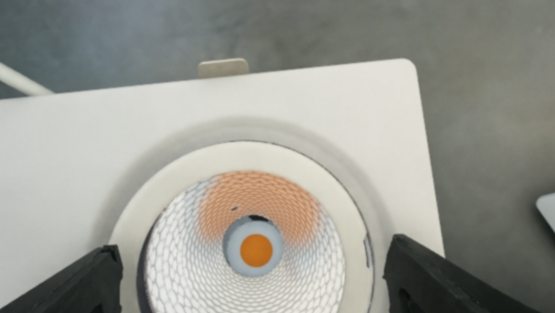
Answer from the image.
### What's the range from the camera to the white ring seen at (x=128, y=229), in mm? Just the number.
102

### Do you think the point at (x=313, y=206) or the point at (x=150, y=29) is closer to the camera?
point at (x=313, y=206)

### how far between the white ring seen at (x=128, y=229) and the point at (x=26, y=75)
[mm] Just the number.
177

